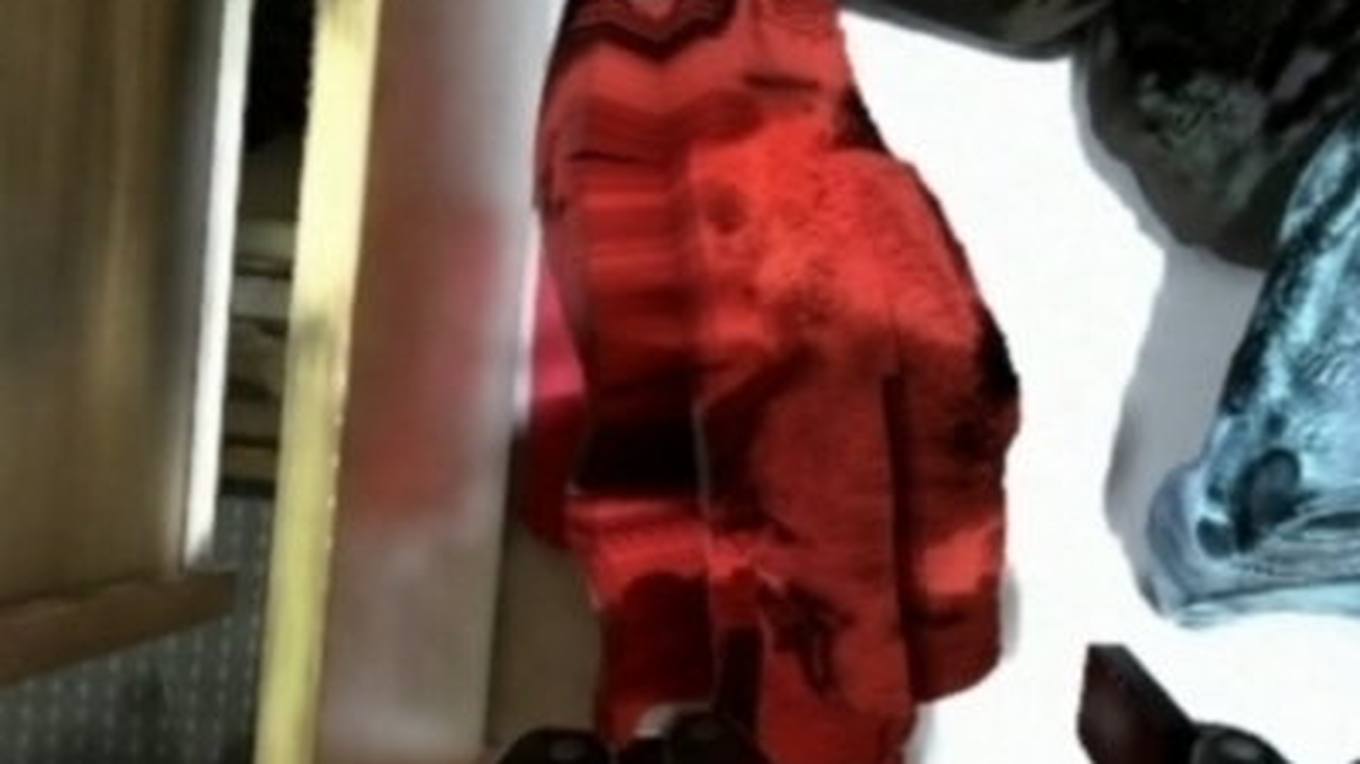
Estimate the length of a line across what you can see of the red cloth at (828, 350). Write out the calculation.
Real span ≈ 12.6 cm
Edges: (583, 373), (1003, 334)
Span in the image = √((1003 − 583)² + (373 − 334)²) = 422 px
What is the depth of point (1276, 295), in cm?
24.5
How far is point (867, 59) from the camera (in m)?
0.322
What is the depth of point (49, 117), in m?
0.224
